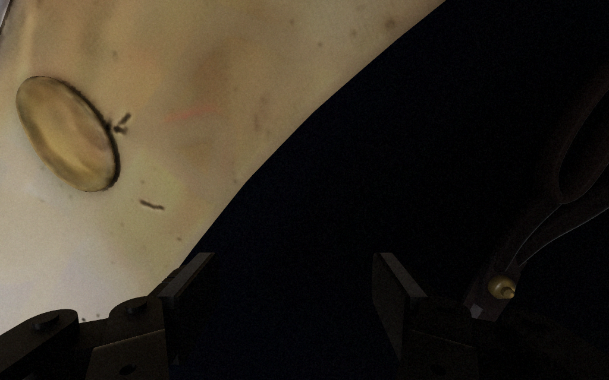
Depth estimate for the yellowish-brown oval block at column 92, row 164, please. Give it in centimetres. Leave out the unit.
18.4

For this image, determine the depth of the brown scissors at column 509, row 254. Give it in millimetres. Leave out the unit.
183

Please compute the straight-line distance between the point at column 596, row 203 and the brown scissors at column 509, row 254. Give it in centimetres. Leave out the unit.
5.7

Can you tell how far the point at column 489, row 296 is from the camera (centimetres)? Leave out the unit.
19.3

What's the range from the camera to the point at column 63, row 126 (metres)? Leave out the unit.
0.179

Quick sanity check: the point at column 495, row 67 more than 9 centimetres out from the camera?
Yes.

